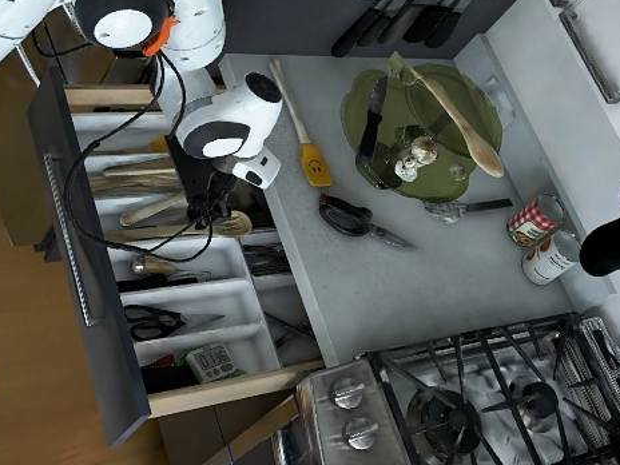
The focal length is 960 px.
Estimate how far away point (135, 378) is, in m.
1.510
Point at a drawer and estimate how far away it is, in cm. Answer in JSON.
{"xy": [58, 148], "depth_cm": 173.4}
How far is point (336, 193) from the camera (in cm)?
187.7
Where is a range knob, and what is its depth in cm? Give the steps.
Position in the image: (364, 430)
Edge pixels: (355, 448), (365, 418)
Size in the image = sqrt((365 - 355)**2 + (448 - 418)**2) = 32 px
Real size ~ 5.2 cm
Depth = focal length * real size / size in the image = 960 * 5.2 / 32 = 156.0 cm
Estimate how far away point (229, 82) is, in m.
1.931
